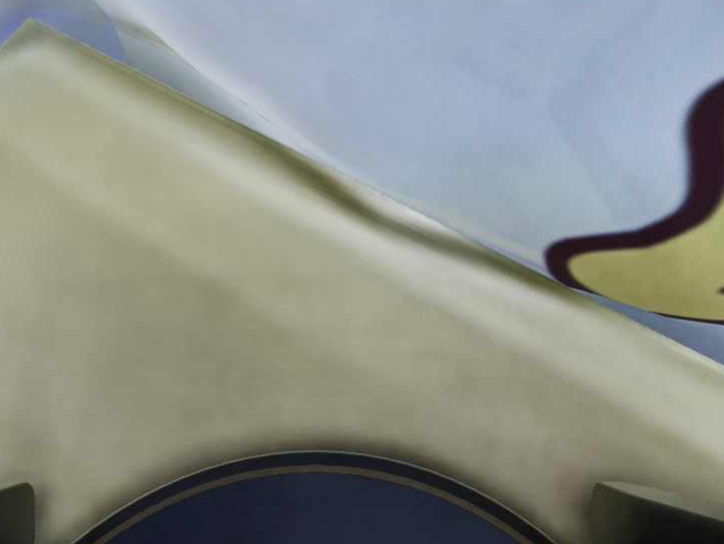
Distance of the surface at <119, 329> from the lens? Roughly 116 mm from the viewpoint.
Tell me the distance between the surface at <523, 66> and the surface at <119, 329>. About 82 mm.
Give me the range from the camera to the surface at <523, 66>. Roughly 83 mm from the viewpoint.
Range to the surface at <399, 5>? It's about 86 mm away.
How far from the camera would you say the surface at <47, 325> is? Roughly 116 mm from the viewpoint.
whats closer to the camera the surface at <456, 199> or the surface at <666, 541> That's the surface at <666, 541>.
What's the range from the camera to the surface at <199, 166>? I'd say 132 mm.
